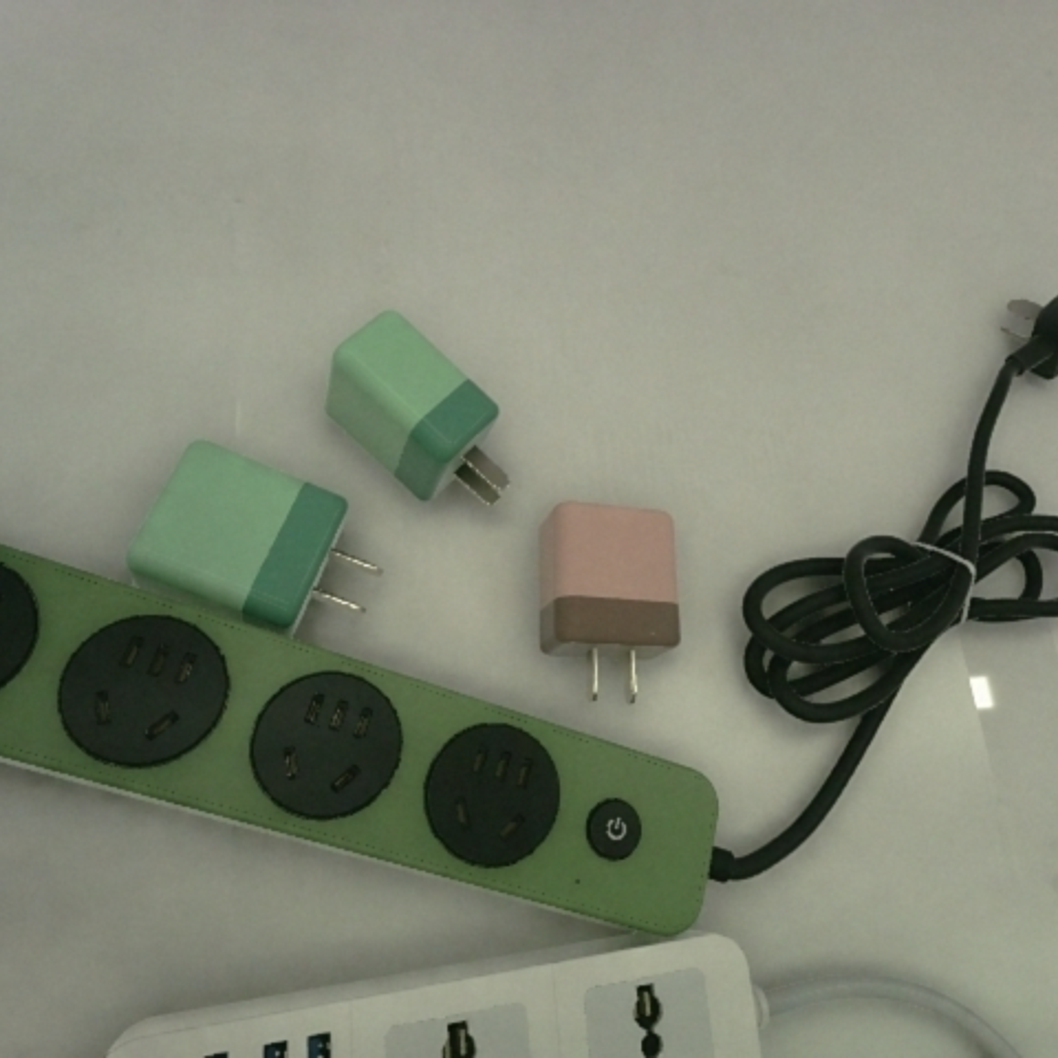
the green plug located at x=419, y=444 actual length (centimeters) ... 6.2
